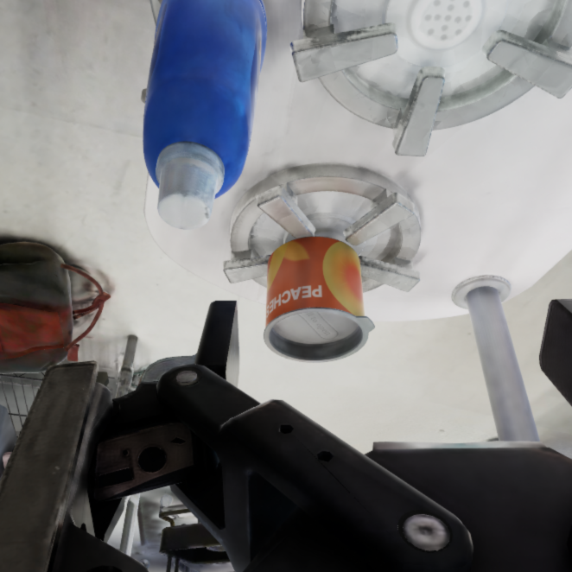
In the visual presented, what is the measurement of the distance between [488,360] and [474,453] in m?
0.335

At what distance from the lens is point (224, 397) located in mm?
107

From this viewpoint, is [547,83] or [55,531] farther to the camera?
[547,83]

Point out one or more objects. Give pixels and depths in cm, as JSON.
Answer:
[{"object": "metal can", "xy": [308, 261], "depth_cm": 35.6}, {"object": "blue detergent bottle", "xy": [198, 89], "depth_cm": 20.6}, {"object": "backpack", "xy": [33, 328], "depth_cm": 107.5}]

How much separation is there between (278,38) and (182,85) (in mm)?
100

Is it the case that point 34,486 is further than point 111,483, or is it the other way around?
point 111,483

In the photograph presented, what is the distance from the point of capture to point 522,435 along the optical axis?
0.373 meters

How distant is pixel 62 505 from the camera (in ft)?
0.254

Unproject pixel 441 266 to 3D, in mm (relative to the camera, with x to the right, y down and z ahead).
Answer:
(117, -15, 432)

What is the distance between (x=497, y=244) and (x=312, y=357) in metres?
0.156

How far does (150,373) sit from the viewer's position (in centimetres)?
12.5

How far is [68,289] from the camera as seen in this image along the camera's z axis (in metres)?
1.141

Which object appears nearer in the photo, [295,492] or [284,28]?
[295,492]

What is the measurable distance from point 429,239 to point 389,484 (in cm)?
34.4

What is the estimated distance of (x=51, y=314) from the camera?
107.0cm

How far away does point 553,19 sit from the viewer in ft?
0.888

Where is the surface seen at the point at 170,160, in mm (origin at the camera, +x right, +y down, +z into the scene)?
(-42, -46, 207)

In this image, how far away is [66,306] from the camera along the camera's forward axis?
109.8 centimetres
